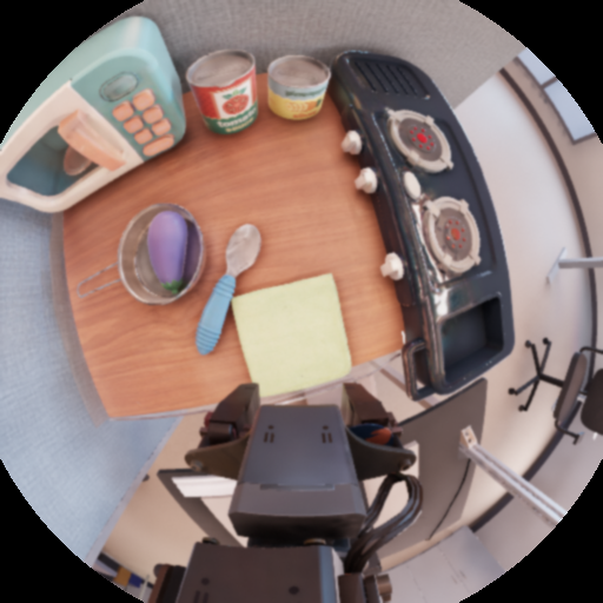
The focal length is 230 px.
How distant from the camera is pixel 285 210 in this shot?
0.223m

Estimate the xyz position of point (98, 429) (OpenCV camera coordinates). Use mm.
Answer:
(-385, 242, 276)

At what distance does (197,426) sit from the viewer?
93.9cm

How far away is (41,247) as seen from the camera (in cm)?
18.6

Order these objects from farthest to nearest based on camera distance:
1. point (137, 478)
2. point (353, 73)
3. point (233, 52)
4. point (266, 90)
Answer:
1. point (137, 478)
2. point (266, 90)
3. point (353, 73)
4. point (233, 52)

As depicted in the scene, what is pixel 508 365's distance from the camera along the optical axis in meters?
1.132

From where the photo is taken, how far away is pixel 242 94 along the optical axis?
0.155m

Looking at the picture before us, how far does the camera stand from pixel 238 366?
228mm

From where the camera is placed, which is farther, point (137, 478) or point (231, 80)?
point (137, 478)

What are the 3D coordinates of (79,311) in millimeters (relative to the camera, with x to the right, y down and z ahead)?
(-282, 13, 202)

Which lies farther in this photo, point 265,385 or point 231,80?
point 265,385

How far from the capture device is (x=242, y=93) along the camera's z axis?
15.3cm

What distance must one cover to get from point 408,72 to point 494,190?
4.805ft

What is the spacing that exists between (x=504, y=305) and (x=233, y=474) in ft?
1.041

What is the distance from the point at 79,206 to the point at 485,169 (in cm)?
188.1

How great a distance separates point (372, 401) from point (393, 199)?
0.177 metres

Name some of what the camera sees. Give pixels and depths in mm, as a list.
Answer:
- dark toy stove (471, 310): 240 mm
- teal toy microwave (94, 147): 119 mm
- green cloth (291, 355): 225 mm
- blue spoon (244, 238): 217 mm
- tomato sauce can (230, 116): 178 mm
- purple toy eggplant (165, 232): 175 mm

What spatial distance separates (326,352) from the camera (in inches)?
9.00
